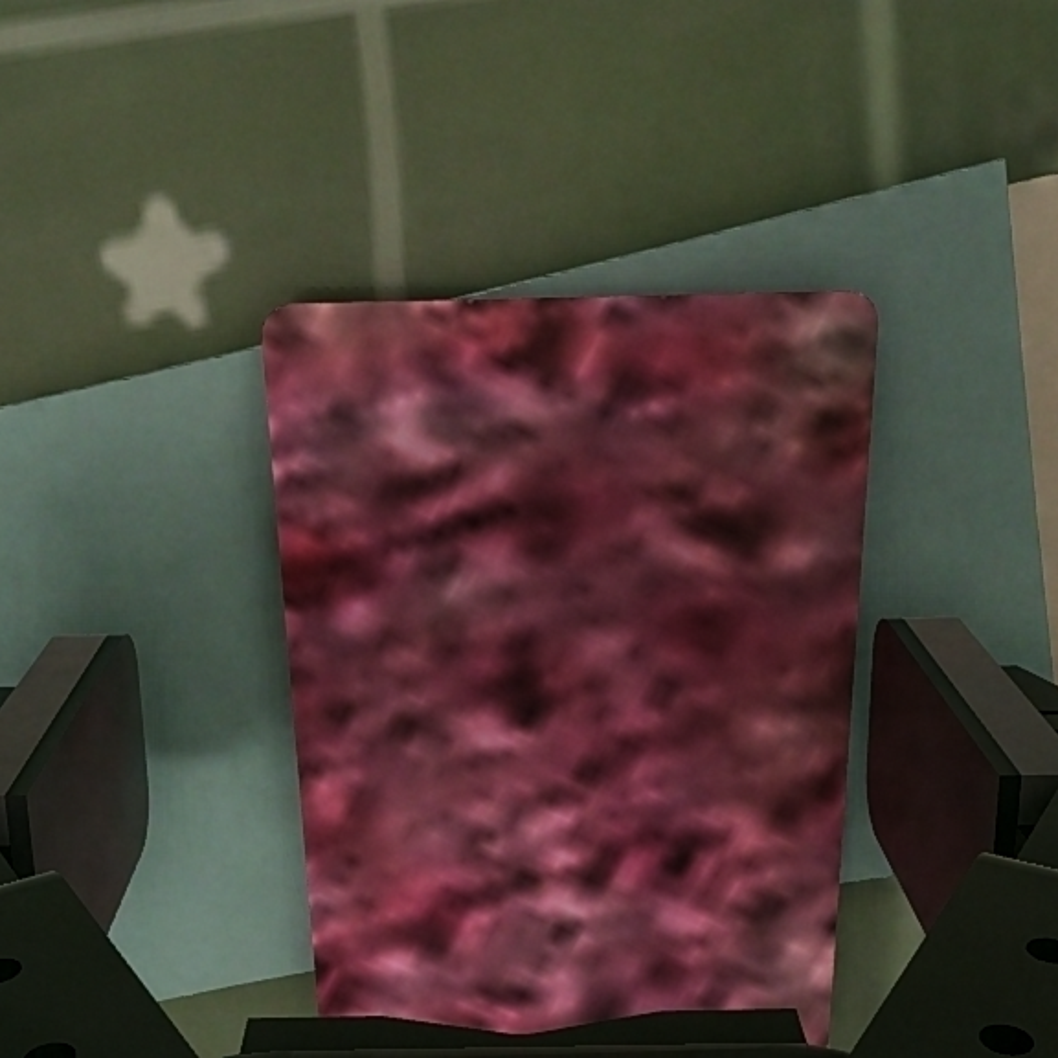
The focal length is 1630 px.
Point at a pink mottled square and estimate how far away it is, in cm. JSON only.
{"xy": [542, 792], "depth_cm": 16.9}
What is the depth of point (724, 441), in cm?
15.9
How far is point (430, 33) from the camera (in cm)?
15.3
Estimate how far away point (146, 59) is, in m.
0.153
